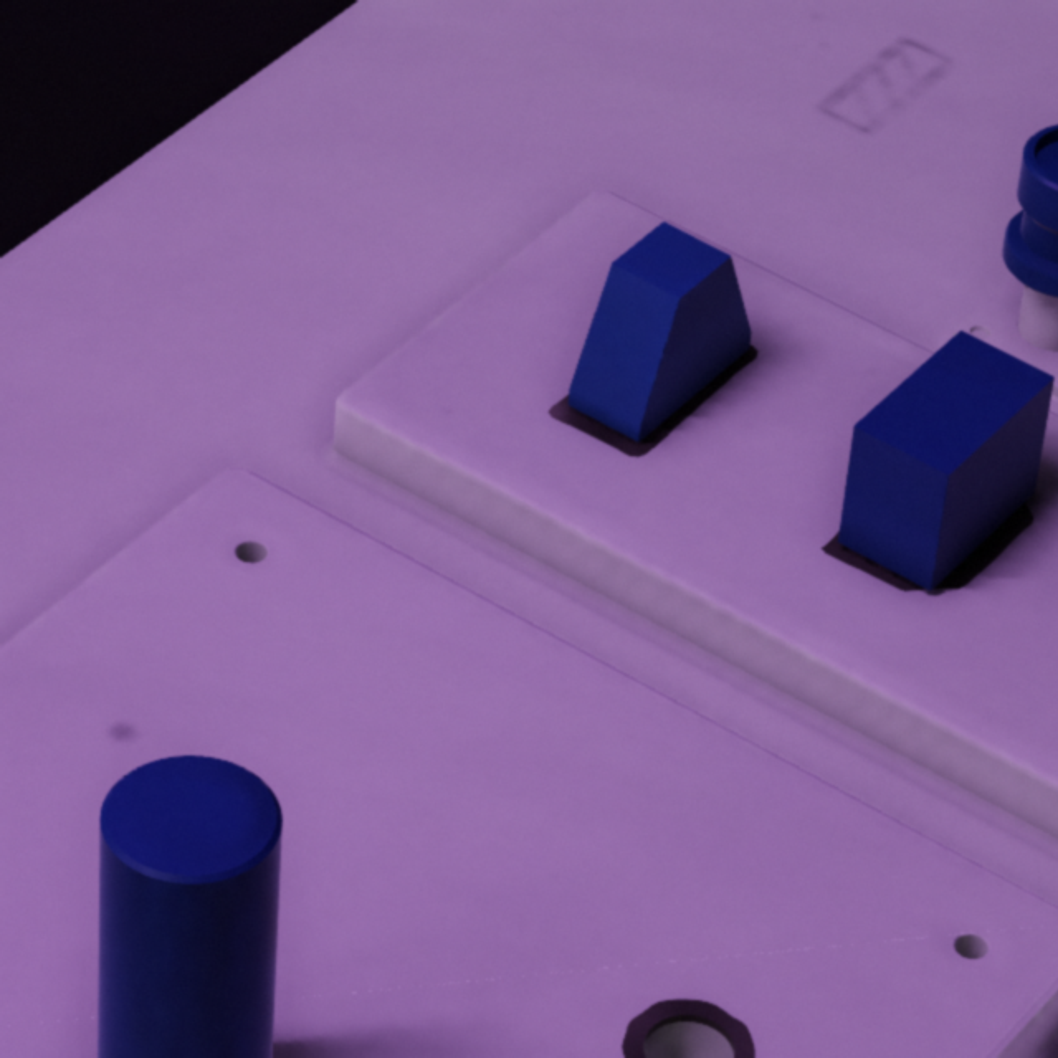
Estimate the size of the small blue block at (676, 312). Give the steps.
Actual span ≈ 2.2 cm
Opposite edges: (616, 429), (711, 246)
Apparent span = √((711 − 616)² + (429 − 246)²) = 206 px
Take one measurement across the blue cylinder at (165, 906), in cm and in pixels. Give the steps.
Actual span ≈ 1.6 cm
Opposite edges: (99, 906), (279, 908)
Apparent span = √((279 − 99)² + (908 − 906)²) = 180 px
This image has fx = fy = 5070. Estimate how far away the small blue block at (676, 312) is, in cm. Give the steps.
Depth = focal length × actual span ÷ apparent span = 5070 × 2.2 ÷ 206 = 54.1 cm
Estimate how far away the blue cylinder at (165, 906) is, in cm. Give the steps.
Depth = focal length × actual span ÷ apparent span = 5070 × 1.6 ÷ 180 = 45.1 cm
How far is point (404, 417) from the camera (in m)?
0.55
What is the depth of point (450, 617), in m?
0.53
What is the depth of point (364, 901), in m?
0.50
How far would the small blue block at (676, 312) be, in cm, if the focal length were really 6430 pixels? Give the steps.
Depth = focal length × actual span ÷ apparent span = 6430 × 2.2 ÷ 206 = 68.7 cm
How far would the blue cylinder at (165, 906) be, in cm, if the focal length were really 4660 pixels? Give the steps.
Depth = focal length × actual span ÷ apparent span = 4660 × 1.6 ÷ 180 = 41.4 cm
